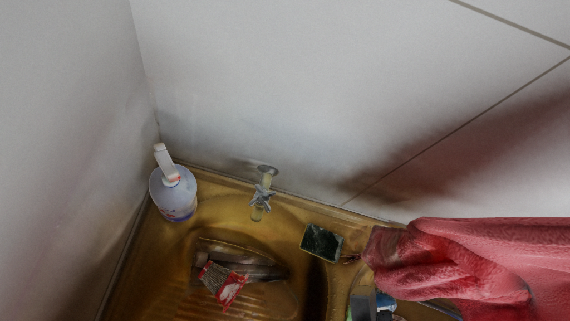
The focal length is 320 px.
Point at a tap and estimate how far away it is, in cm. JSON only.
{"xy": [265, 185], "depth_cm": 68.3}
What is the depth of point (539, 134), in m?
0.425
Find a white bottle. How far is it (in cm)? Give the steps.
Position in the image: (170, 202)
Edges: (149, 193), (195, 193)
Size in pixels = 195 - 149 = 46 px
True size ≈ 8.1 cm
Depth = focal length * true size / size in pixels = 320 * 8.1 / 46 = 56.3 cm
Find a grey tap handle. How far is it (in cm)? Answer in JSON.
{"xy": [263, 195], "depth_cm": 63.3}
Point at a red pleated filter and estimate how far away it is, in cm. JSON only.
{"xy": [222, 276], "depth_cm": 75.7}
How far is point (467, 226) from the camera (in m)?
0.397
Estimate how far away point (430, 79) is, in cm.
37.8
